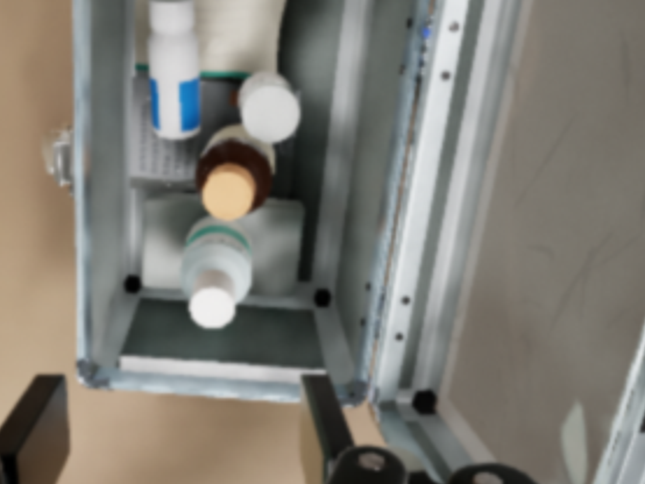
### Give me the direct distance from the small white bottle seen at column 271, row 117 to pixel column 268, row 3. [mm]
~72 mm

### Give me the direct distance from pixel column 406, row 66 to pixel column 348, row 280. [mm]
~152 mm

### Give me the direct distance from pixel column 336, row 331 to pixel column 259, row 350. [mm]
~57 mm

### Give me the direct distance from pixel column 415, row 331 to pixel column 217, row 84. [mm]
~194 mm

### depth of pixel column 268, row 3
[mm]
~380 mm

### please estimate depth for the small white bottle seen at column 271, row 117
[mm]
~364 mm

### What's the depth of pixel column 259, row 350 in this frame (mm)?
~402 mm

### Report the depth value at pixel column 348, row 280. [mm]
~416 mm

